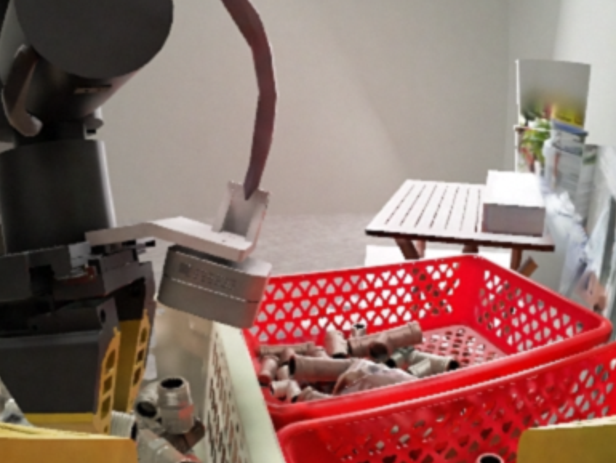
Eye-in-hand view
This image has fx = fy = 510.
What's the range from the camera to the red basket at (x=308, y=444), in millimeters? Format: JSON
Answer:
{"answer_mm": 302}
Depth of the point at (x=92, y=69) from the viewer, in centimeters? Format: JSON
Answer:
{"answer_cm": 14.5}
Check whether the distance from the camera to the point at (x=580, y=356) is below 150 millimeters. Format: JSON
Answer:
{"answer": false}
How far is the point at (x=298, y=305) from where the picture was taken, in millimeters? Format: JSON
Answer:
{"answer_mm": 558}
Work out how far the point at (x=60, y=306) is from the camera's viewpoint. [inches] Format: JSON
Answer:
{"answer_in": 7.8}
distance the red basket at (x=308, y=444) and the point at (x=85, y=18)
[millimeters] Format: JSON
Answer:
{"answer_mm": 265}
